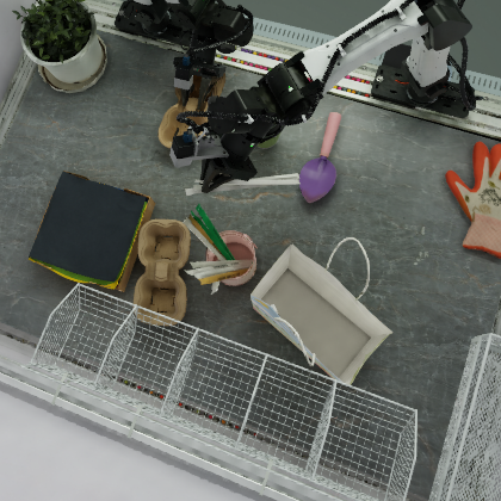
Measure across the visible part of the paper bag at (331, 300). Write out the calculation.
Real size ≈ 22.6 cm
Edges: (283, 252), (377, 346)
Size in the image = √((377 − 283)² + (346 − 252)²) = 133 px
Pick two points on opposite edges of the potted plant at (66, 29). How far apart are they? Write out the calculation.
Real size ≈ 16.8 cm
Edges: (21, 42), (95, 22)
Size in the image = √((95 − 21)² + (42 − 22)²) = 77 px
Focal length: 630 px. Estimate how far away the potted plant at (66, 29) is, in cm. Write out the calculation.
Depth = focal length × real size ÷ size in the image = 630 × 16.8 ÷ 77 = 137.5 cm
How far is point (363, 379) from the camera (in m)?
1.214
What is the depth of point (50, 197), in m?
1.417
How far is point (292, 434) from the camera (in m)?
1.205
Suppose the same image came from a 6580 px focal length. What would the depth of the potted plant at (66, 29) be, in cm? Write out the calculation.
Depth = focal length × real size ÷ size in the image = 6580 × 16.8 ÷ 77 = 1435.6 cm
